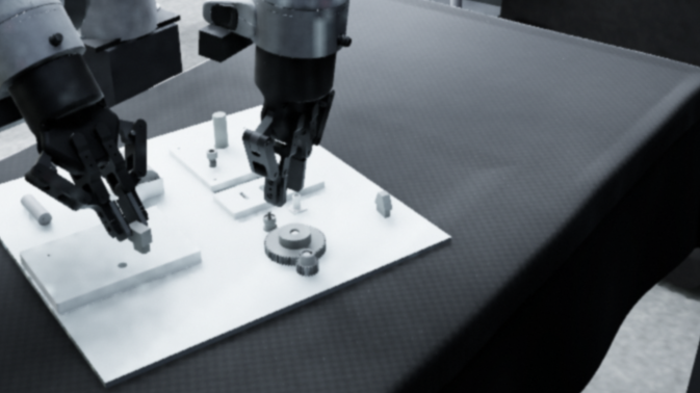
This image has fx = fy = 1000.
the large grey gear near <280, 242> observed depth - 100.3 centimeters
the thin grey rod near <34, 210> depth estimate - 105.8 centimeters
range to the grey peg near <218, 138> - 117.8 centimeters
